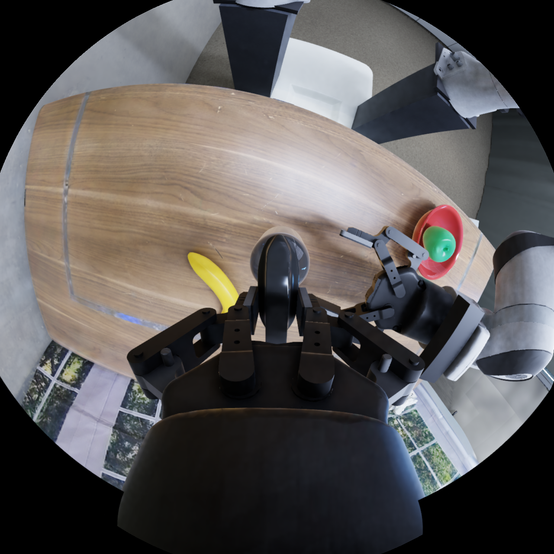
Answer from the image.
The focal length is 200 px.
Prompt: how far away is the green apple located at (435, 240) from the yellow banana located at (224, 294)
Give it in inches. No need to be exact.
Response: I get 16 in.

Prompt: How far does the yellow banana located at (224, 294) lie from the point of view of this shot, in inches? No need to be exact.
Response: Around 13 in.

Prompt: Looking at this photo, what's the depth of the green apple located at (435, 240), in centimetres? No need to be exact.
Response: About 30 cm.

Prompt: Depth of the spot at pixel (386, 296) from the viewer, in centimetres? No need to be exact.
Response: It's roughly 21 cm from the lens.

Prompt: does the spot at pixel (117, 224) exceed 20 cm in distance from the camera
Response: Yes.

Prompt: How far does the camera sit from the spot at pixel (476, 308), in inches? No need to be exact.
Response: Around 5 in.

